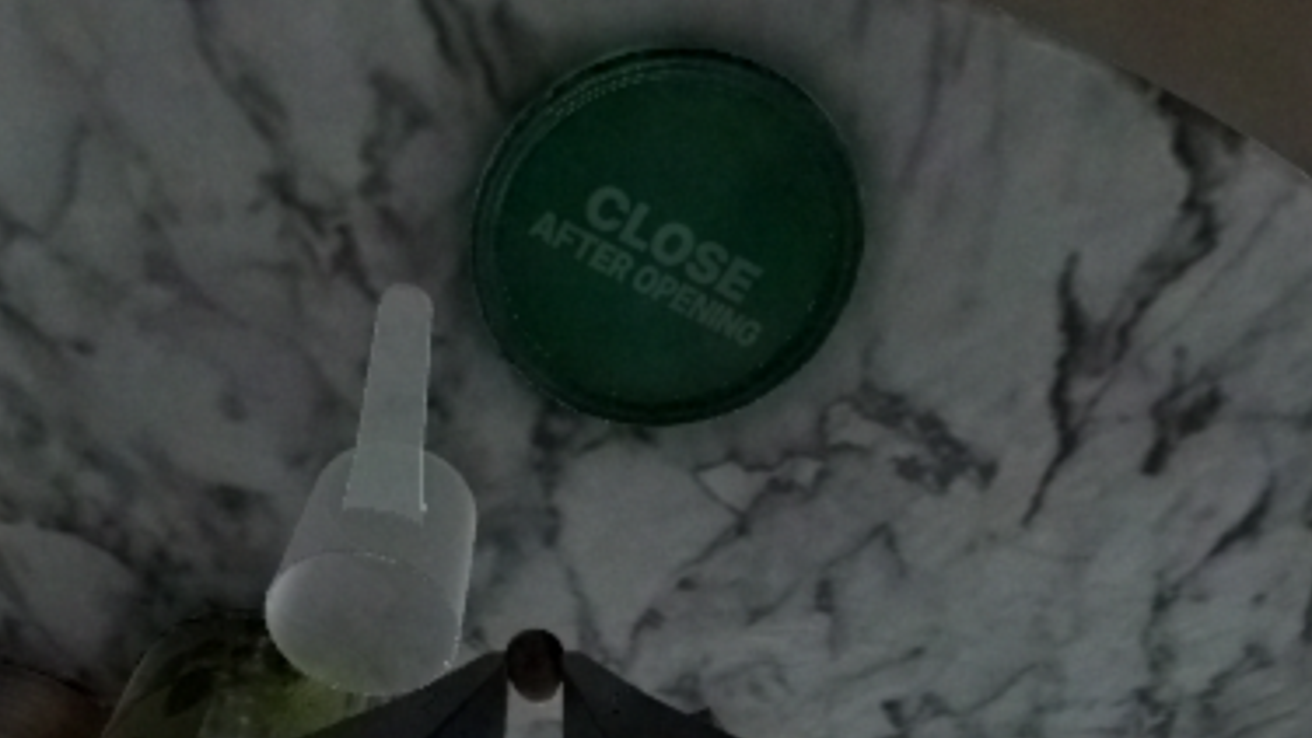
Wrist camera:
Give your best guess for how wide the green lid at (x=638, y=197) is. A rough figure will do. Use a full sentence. The green lid at (x=638, y=197) is approximately 3 inches in width.
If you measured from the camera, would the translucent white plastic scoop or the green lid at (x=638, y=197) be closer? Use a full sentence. Of the translucent white plastic scoop and the green lid at (x=638, y=197), nearest the camera position is the green lid.
